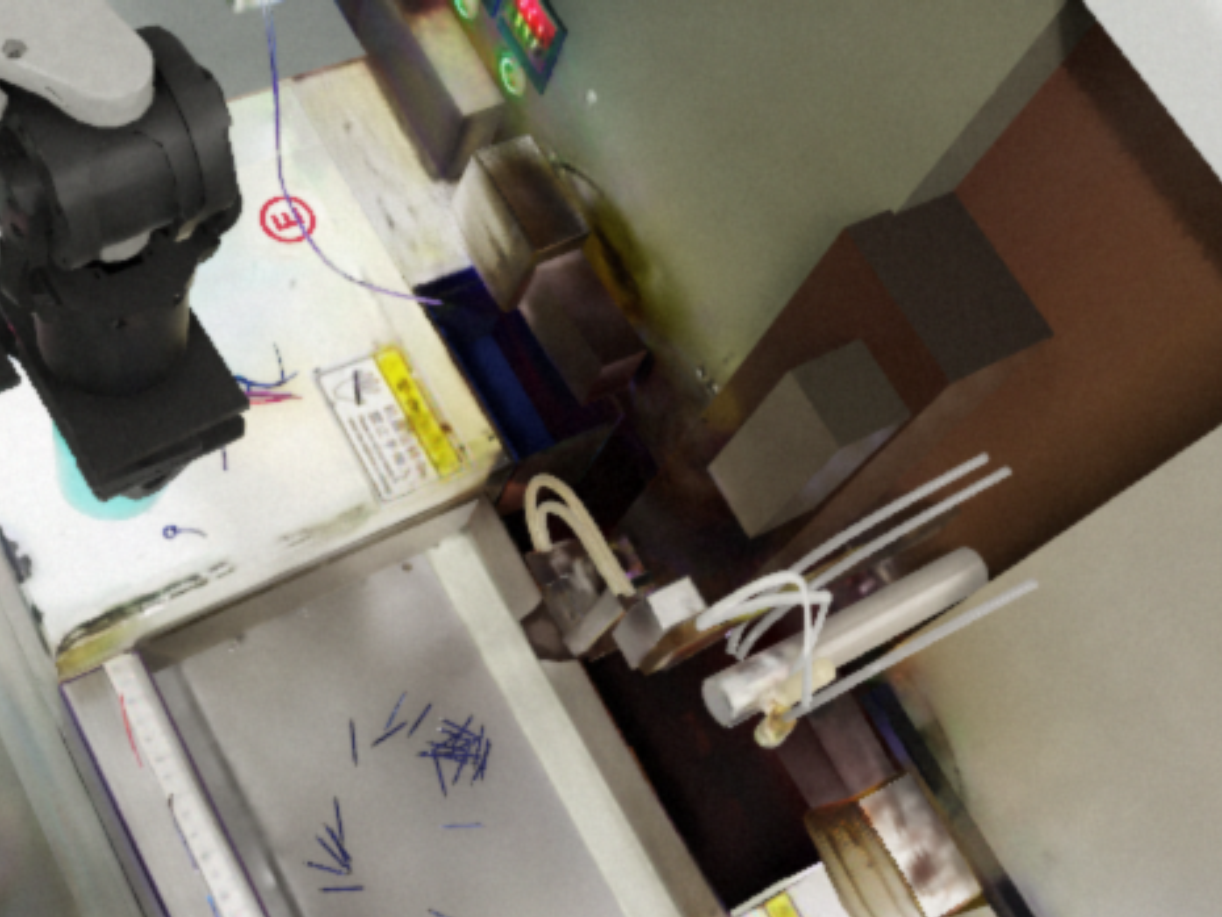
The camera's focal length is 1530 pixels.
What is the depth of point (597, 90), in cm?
73.4
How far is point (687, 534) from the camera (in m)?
0.776
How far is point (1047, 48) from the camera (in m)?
0.509
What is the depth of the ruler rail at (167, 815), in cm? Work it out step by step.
True size ≈ 4.5 cm
Edge pixels: (121, 838), (209, 795)
Size in pixels = √((209 - 121)² + (838 - 795)²) = 98 px
Depth = focal length · true size / size in pixels = 1530 · 4.5 / 98 = 70.3 cm
